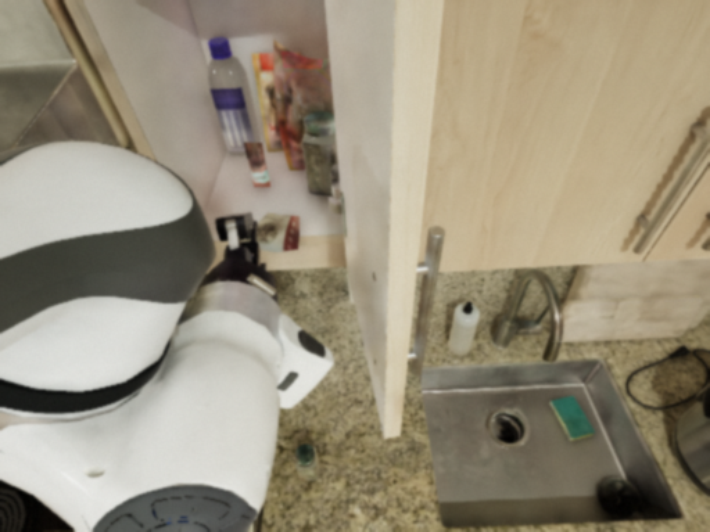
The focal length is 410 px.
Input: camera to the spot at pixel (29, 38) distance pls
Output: approximately 357mm
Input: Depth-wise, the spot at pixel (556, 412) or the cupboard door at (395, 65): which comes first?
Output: the cupboard door at (395, 65)
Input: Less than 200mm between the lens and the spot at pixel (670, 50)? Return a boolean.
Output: false
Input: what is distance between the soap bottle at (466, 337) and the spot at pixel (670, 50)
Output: approximately 807mm
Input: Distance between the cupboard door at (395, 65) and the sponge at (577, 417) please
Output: approximately 1269mm
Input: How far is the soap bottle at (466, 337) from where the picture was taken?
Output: approximately 1085mm
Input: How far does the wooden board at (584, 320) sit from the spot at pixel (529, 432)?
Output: approximately 350mm
